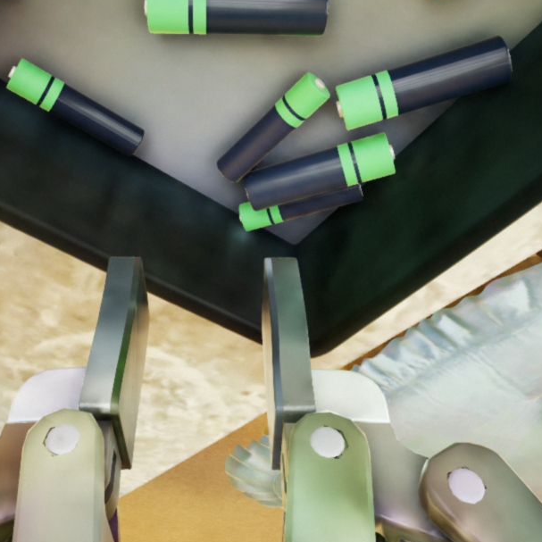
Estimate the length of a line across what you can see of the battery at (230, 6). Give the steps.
Real span ≈ 4.9 cm
Edge pixels: (144, 5), (328, 9)
Apparent span = sqrt((328 - 144)^2 + (9 - 5)^2) = 184 px
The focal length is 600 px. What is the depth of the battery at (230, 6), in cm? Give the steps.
Distance = focal length * real span / apparent span = 600 * 4.9 / 184 = 16.0 cm
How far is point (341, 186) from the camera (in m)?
0.203
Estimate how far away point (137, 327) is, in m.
0.118
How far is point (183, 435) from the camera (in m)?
0.345
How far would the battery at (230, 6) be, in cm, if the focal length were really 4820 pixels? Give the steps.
Distance = focal length * real span / apparent span = 4820 * 4.9 / 184 = 128.4 cm
